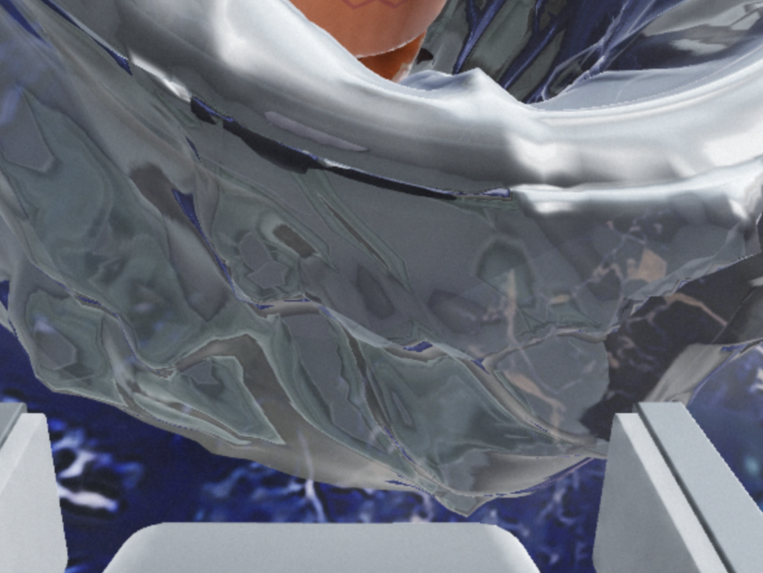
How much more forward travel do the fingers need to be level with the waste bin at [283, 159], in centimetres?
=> 1.8
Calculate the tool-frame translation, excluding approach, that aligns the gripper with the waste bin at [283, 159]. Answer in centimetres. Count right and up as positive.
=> -0.7, 4.4
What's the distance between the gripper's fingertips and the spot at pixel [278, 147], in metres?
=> 0.049
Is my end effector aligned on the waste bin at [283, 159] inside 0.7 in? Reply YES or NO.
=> NO.
